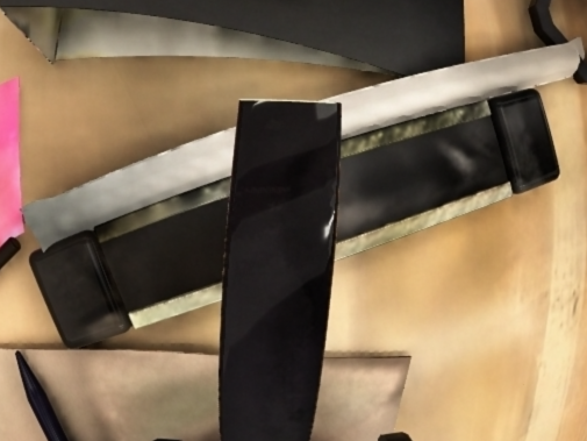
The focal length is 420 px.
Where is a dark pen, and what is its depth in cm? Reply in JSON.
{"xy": [50, 428], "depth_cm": 15.6}
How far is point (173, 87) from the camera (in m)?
0.146
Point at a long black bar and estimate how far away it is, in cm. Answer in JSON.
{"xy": [417, 166], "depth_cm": 14.0}
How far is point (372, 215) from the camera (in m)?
0.142
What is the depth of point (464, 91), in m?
0.134
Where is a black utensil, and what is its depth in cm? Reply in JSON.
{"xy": [284, 140], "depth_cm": 6.3}
